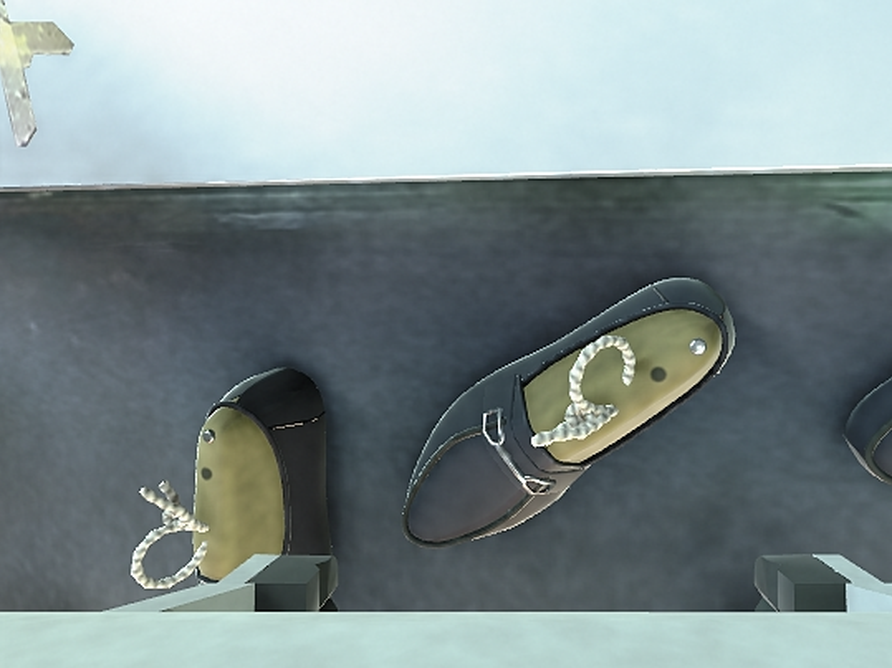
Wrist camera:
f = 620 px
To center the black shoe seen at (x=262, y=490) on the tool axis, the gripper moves 16 centimetres left and 4 centimetres down.
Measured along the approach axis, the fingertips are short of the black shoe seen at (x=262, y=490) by 26 centimetres.
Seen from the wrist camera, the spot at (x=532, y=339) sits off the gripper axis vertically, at 5 centimetres up.
